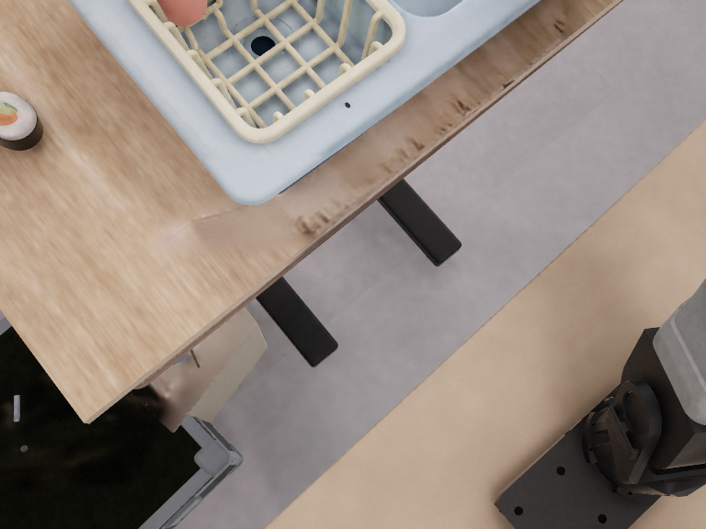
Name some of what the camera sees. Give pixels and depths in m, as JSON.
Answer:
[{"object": "blue toy sink", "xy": [415, 61], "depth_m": 0.451}, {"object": "yellow dish rack", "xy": [262, 135], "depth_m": 0.423}]

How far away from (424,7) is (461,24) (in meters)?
0.076

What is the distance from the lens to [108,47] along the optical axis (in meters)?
0.446

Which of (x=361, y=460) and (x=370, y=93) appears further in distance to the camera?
(x=361, y=460)

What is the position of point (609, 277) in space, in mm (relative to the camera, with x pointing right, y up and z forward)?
(196, -10, 536)

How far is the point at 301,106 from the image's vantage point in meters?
0.430

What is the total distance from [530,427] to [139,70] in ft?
1.177

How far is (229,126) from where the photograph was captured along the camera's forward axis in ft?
1.419

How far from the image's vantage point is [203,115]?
1.423 ft

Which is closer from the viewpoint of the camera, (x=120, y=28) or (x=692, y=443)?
(x=692, y=443)

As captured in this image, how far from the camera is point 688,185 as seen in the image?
56.0 cm

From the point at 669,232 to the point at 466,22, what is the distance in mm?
235

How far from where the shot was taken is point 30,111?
0.487m

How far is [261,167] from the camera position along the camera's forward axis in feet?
1.397

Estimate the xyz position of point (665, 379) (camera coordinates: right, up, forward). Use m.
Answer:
(0.162, -0.060, 0.364)

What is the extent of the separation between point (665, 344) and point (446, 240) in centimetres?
82.6

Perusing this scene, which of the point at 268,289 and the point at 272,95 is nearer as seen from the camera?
the point at 272,95

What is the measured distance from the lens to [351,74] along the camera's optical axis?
438mm
